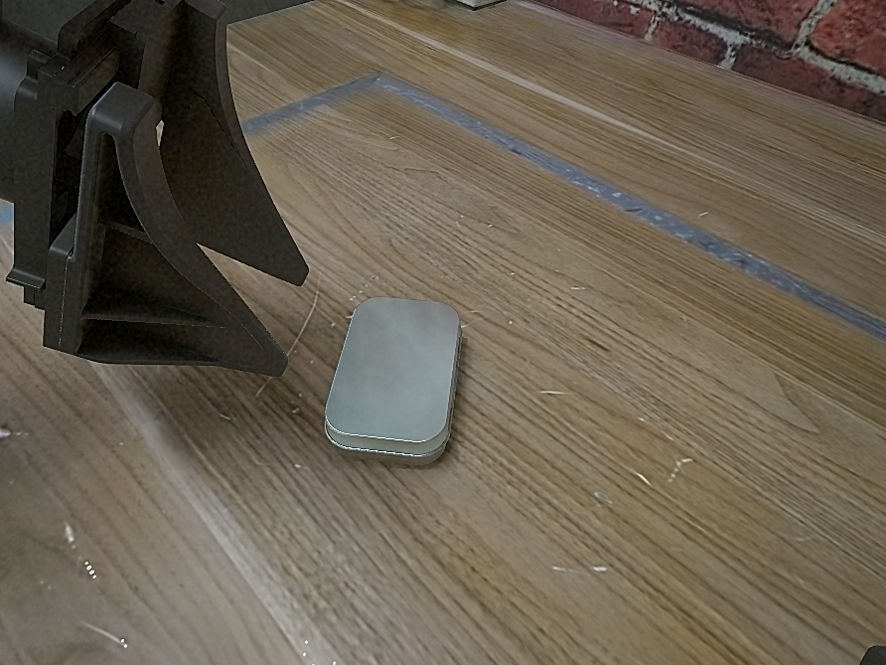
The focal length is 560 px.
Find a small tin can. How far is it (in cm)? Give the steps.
Pixel: (393, 415)
Opposite edges: (335, 372), (455, 387)
Size in pixels = sqrt((455 - 335)^2 + (387 - 372)^2) = 121 px
True size ≈ 6.1 cm
Distance from the camera = focal length * true size / size in pixels = 560 * 6.1 / 121 = 28.2 cm
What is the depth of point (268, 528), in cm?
25.4
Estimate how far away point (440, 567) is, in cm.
24.4
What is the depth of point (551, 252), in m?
0.380
